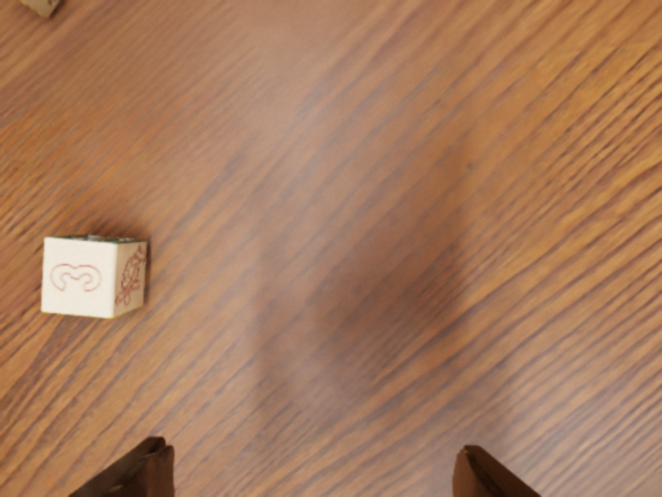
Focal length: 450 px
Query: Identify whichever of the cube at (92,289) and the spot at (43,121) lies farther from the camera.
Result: the spot at (43,121)
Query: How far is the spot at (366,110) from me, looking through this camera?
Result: 19.9 cm
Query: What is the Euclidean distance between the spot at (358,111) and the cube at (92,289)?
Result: 13.3 cm
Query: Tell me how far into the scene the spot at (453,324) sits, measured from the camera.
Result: 20.4 cm
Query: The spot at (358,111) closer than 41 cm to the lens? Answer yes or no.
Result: yes
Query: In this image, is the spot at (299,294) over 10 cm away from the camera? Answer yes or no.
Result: yes
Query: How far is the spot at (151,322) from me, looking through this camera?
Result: 20.8 cm
